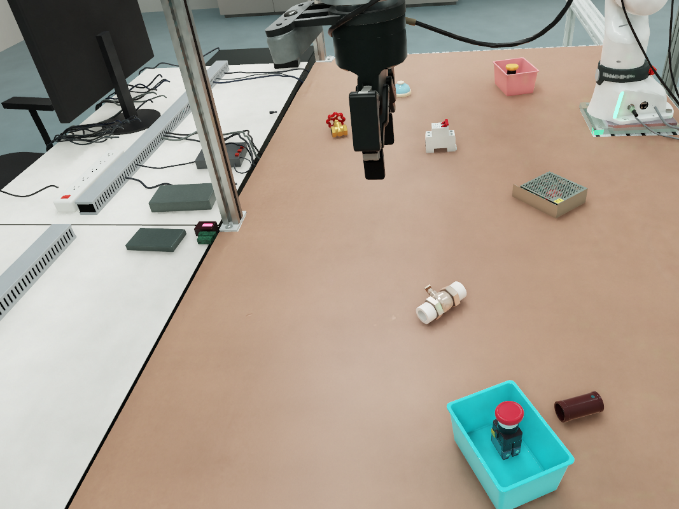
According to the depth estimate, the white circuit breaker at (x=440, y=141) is 1.52 m from the camera.
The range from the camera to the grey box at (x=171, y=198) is 1.45 m.
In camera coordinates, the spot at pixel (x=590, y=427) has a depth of 0.81 m.
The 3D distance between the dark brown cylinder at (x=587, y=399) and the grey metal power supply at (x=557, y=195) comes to 0.56 m.
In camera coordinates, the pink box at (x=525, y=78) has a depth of 1.77 m.
